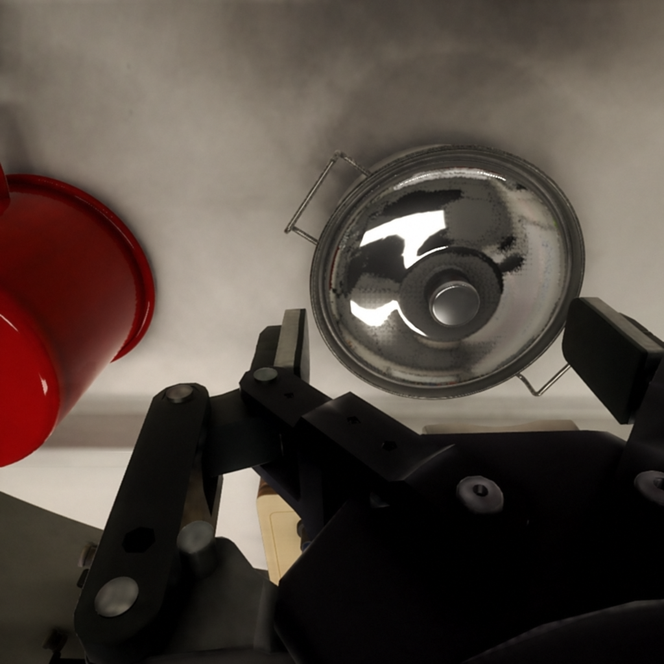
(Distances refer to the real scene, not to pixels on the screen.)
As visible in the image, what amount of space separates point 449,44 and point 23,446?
20.0 cm

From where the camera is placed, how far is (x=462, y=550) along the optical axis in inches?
2.70

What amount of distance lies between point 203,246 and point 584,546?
18.1 cm

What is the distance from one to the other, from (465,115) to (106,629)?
191 millimetres

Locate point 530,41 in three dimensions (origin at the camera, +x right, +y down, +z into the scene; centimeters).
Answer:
(7.1, -10.3, 17.9)

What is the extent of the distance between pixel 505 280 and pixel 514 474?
10.1 cm

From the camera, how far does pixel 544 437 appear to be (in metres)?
0.095

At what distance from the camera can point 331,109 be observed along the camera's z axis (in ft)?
0.620

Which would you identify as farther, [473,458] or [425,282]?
[425,282]

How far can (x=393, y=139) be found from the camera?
19.4cm

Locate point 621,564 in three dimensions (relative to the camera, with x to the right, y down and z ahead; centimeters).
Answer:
(4.1, 3.3, 7.1)

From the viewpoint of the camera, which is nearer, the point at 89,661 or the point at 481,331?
the point at 89,661

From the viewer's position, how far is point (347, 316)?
18.4cm

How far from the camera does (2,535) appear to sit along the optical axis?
1.387 meters

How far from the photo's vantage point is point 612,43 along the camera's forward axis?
179mm

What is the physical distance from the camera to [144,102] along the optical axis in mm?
188

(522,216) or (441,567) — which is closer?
(441,567)
